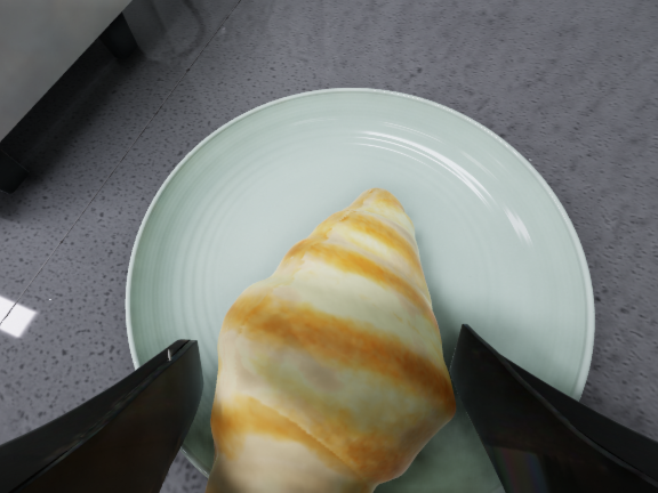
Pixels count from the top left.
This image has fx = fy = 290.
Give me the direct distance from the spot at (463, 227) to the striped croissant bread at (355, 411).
11.6 cm

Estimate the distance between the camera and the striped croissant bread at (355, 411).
I'd estimate 7.5 cm.

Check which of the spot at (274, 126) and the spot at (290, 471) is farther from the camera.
The spot at (274, 126) is farther.

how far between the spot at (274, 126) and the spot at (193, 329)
Straight line: 11.9 cm.

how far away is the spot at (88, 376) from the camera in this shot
About 13.5 cm from the camera.

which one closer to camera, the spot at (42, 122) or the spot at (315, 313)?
The spot at (315, 313) is in front.

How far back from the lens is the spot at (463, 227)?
15.9 cm or so.

